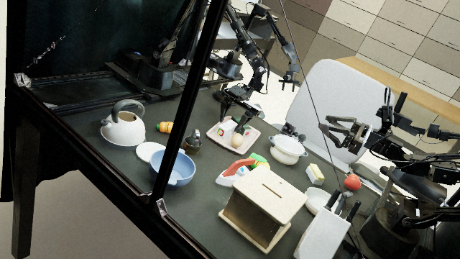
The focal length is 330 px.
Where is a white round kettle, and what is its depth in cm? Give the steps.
Position in the image: (125, 127)
Opposite edges: (121, 100), (121, 150)
Span in the image = 150 − 100 = 50 px
Real span ≈ 13.6 cm
Depth = focal length × real span / span in the image = 330 × 13.6 / 50 = 89.8 cm
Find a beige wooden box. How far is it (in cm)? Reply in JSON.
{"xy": [271, 201], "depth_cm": 75.7}
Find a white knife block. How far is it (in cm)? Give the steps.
Position in the image: (324, 246)
Opposite edges: (305, 231), (337, 249)
Span in the image = √((337 − 305)² + (249 − 231)²) = 37 px
Real span ≈ 8.7 cm
Depth = focal length × real span / span in the image = 330 × 8.7 / 37 = 77.6 cm
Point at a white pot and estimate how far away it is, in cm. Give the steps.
Position in the image: (292, 155)
Opposite edges: (272, 135), (297, 160)
Span in the image = √((297 − 272)² + (160 − 135)²) = 35 px
Real span ≈ 12.4 cm
Depth = focal length × real span / span in the image = 330 × 12.4 / 35 = 116.9 cm
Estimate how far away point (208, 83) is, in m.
1.481
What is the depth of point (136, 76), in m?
1.233
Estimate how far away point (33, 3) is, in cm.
90.2
